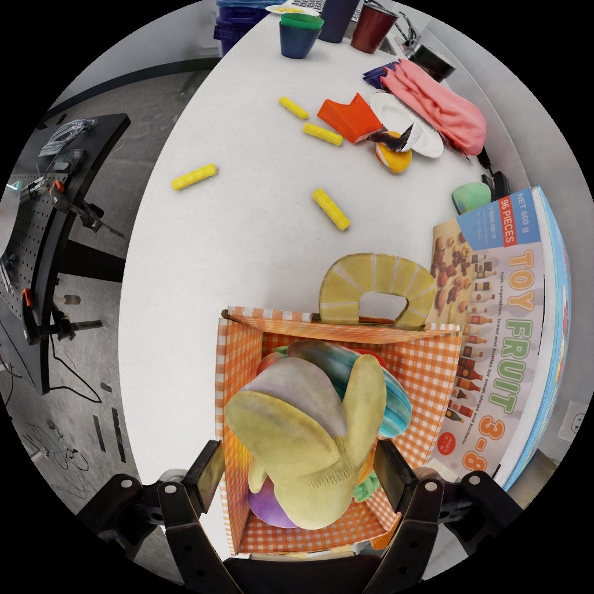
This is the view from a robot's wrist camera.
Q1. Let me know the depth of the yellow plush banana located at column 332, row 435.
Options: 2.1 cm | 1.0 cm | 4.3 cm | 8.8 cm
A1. 8.8 cm

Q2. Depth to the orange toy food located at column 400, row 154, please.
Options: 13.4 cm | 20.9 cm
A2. 20.9 cm

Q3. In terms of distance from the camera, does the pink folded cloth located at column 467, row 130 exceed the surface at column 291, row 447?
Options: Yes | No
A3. Yes

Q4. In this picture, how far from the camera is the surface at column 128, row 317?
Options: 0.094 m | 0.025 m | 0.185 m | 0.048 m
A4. 0.185 m

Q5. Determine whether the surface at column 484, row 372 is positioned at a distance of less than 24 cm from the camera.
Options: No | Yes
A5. Yes

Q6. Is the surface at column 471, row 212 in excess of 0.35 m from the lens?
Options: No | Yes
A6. No

